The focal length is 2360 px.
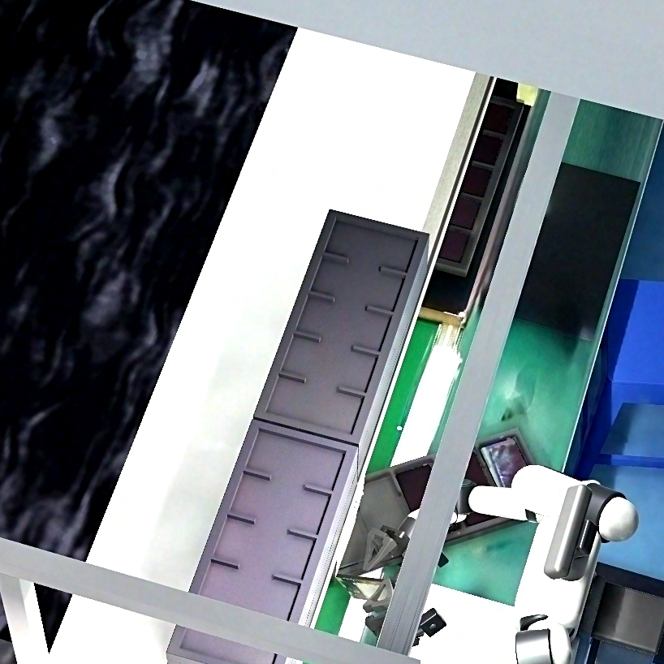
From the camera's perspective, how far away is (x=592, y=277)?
5.20 meters

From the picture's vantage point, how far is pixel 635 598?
4224 mm

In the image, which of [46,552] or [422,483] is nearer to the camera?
[46,552]

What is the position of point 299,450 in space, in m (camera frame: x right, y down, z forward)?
(-0.060, 0.216, 4.301)

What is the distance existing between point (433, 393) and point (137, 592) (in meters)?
1.59

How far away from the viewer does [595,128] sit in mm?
5428

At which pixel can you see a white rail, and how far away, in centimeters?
[449, 337], 510.6 centimeters

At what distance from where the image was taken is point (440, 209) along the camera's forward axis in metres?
4.75

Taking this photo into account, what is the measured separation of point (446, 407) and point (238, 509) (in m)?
0.90

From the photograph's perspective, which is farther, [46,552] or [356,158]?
[356,158]

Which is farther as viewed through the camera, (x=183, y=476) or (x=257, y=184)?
(x=257, y=184)

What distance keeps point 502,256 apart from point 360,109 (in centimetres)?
103.1

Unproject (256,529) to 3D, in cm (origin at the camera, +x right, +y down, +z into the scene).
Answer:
(-13.6, 35.3, 421.1)

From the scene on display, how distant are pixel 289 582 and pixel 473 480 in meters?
0.84

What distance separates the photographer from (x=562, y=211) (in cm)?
529.5

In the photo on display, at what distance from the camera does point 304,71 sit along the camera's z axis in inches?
194.36

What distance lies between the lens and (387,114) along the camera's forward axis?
487.8 cm

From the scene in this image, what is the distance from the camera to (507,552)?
4.83m
